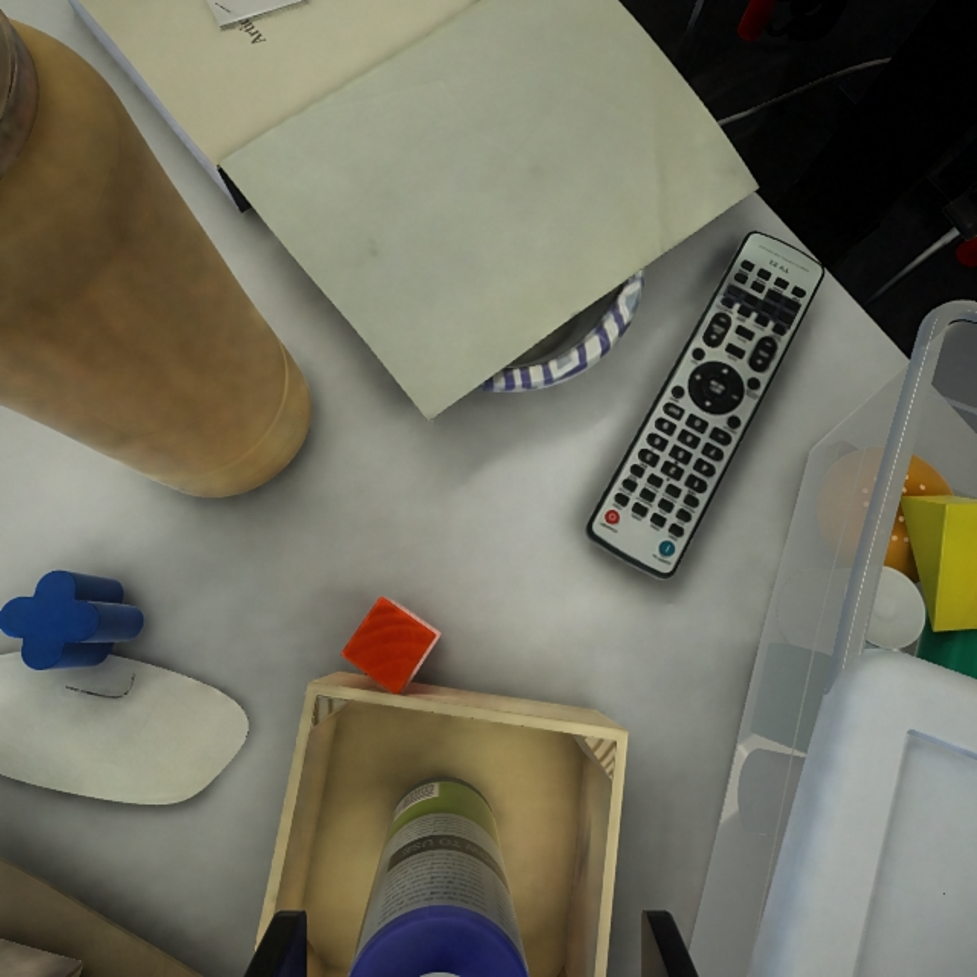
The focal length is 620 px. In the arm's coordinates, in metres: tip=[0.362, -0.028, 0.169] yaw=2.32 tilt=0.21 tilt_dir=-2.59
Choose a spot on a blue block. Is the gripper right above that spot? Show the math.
Blue block: at (84, 631)
Going straight down, the gripper lands at: (468, 780)
Offset right in the image ≈ -0.169 m
Offset up in the image ≈ 0.070 m
Image right, in the arm's axes = (cos(yaw), sin(yaw)) = (cos(2.32), sin(2.32)) = (-0.681, 0.732)
Image up, in the arm's axes = (-sin(yaw), cos(yaw)) = (-0.732, -0.681)
Move = offset right * image right + offset up * image up = -0.169 * (-0.681, 0.732) + 0.070 * (-0.732, -0.681) = (0.064, -0.171) m
Target = tip + move = (0.362, -0.028) + (0.064, -0.171) = (0.426, -0.199) m
Length of the move = sqrt(0.064^2 + (-0.171)^2) = 0.183 m
Lined up (within 0.02 m)? 0.183 >= 0.02, so no
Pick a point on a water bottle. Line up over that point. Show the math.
Water bottle: at (118, 342)
Going straight down, the gripper lands at: (468, 780)
Offset right in the image ≈ -0.102 m
Offset up in the image ≈ 0.149 m
Image right, in the arm's axes = (cos(yaw), sin(yaw)) = (cos(2.32), sin(2.32)) = (-0.681, 0.732)
Image up, in the arm's axes = (-sin(yaw), cos(yaw)) = (-0.732, -0.681)
Move = offset right * image right + offset up * image up = -0.102 * (-0.681, 0.732) + 0.149 * (-0.732, -0.681) = (-0.040, -0.176) m
Target = tip + move = (0.362, -0.028) + (-0.040, -0.176) = (0.322, -0.204) m
Length of the move = sqrt((-0.040)^2 + (-0.176)^2) = 0.180 m
Lined up before the move (within 0.02 m)? 0.180 >= 0.02, so no
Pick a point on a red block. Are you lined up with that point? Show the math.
Red block: at (382, 634)
Going straight down, the gripper lands at: (468, 780)
Offset right in the image ≈ -0.037 m
Offset up in the image ≈ 0.069 m
Image right, in the arm's axes = (cos(yaw), sin(yaw)) = (cos(2.32), sin(2.32)) = (-0.681, 0.732)
Image up, in the arm's axes = (-sin(yaw), cos(yaw)) = (-0.732, -0.681)
Move = offset right * image right + offset up * image up = -0.037 * (-0.681, 0.732) + 0.069 * (-0.732, -0.681) = (-0.025, -0.074) m
Target = tip + move = (0.362, -0.028) + (-0.025, -0.074) = (0.337, -0.102) m
Length of the move = sqrt((-0.025)^2 + (-0.074)^2) = 0.078 m
Lined up (within 0.02 m)? 0.078 >= 0.02, so no
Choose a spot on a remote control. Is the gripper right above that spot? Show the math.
Remote control: at (696, 402)
Going straight down, the gripper lands at: (468, 780)
Offset right in the image ≈ 0.118 m
Offset up in the image ≈ 0.188 m
Image right, in the arm's axes = (cos(yaw), sin(yaw)) = (cos(2.32), sin(2.32)) = (-0.681, 0.732)
Image up, in the arm's axes = (-sin(yaw), cos(yaw)) = (-0.732, -0.681)
Move = offset right * image right + offset up * image up = 0.118 * (-0.681, 0.732) + 0.188 * (-0.732, -0.681) = (-0.218, -0.042) m
Target = tip + move = (0.362, -0.028) + (-0.218, -0.042) = (0.144, -0.070) m
Length of the move = sqrt((-0.218)^2 + (-0.042)^2) = 0.222 m
Lined up (within 0.02 m)? 0.222 >= 0.02, so no
